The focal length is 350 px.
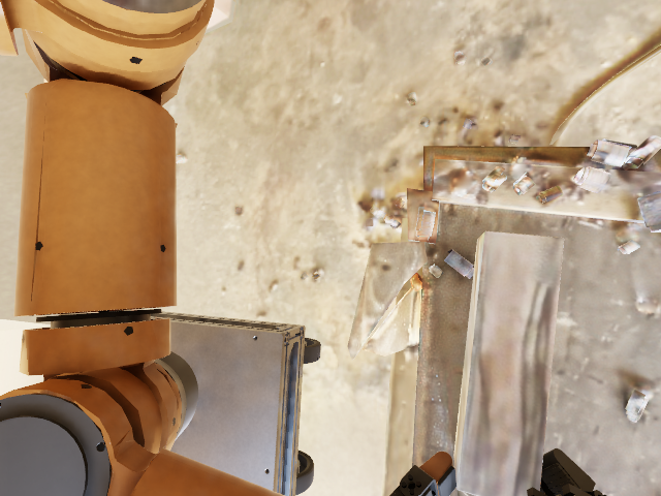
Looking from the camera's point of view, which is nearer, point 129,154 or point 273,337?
point 129,154

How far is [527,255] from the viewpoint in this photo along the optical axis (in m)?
0.271

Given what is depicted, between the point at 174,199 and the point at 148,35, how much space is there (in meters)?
0.097

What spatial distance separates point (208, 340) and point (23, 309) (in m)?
0.591

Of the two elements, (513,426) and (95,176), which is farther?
(513,426)

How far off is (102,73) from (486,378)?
1.108ft

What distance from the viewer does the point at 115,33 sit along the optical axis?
18.0cm

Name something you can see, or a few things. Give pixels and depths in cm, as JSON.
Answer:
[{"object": "curled shaving", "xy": [492, 182], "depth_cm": 33.0}, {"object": "turned wooden leg", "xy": [505, 431], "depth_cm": 26.5}]

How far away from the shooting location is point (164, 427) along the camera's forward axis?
208 mm

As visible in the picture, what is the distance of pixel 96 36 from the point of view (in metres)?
0.176

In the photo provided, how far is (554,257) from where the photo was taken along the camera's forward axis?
265 mm

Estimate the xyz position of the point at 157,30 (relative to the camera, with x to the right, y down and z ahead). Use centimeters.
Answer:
(-9.4, -11.8, 18.9)

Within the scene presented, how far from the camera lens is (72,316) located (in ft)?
0.622

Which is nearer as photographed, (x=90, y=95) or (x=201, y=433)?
(x=90, y=95)

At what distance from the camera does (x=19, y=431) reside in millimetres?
150

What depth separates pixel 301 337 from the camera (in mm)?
810

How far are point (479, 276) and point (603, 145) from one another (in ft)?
0.584

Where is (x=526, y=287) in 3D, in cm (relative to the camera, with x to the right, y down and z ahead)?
(15.1, 3.1, 26.9)
